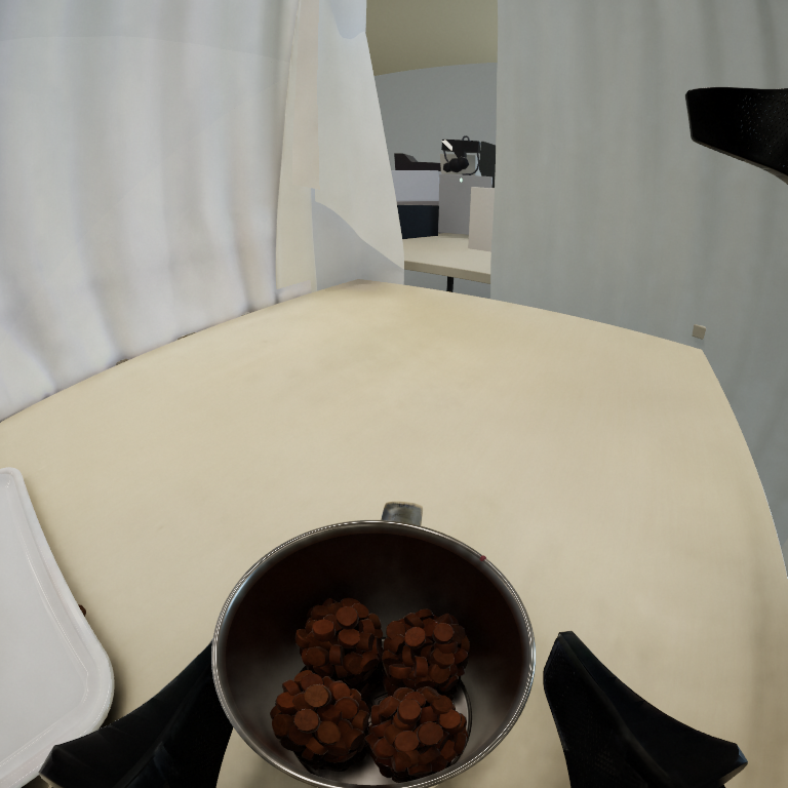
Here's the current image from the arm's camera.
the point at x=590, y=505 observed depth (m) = 0.232
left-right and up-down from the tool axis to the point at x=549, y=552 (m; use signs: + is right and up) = [0.087, -0.030]
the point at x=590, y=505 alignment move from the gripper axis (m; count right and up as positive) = [0.129, -0.022]
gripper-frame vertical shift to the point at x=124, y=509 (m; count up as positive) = -0.022
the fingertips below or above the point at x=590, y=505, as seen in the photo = below
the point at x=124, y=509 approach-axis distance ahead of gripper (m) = 0.111
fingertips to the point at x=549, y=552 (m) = 0.132
